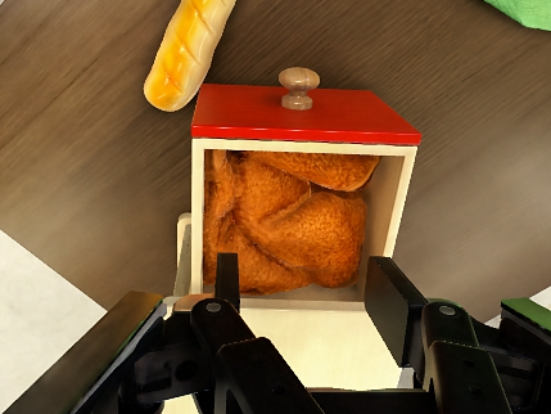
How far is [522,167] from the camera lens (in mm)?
350

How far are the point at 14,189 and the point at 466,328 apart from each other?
1.047 feet

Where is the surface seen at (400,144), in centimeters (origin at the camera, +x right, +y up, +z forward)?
(6.2, 3.2, 22.7)

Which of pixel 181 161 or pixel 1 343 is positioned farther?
pixel 1 343

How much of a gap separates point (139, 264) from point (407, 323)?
273 millimetres

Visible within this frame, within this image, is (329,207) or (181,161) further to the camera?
(181,161)

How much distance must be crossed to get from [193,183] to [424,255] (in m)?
0.235

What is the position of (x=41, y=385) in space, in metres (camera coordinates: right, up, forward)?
(-0.043, -0.032, 0.081)

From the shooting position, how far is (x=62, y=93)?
28.9 cm

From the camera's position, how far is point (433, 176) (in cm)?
34.7

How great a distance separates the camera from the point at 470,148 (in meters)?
0.338

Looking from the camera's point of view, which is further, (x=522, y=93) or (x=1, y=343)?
(x=1, y=343)

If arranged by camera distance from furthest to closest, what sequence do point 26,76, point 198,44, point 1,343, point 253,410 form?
point 1,343 → point 26,76 → point 198,44 → point 253,410

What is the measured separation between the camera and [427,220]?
36.6 cm

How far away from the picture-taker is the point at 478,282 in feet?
1.321

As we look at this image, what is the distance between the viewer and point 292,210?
27.2 centimetres

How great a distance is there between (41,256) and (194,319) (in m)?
0.290

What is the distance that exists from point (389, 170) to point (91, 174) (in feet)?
0.692

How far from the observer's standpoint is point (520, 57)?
0.308 m

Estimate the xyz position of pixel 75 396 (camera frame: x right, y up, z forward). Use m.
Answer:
(-0.036, -0.034, 0.080)

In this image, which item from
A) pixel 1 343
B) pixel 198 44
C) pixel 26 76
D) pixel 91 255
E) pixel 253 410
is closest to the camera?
pixel 253 410

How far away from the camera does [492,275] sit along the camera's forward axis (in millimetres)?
400

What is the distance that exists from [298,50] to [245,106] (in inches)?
2.86
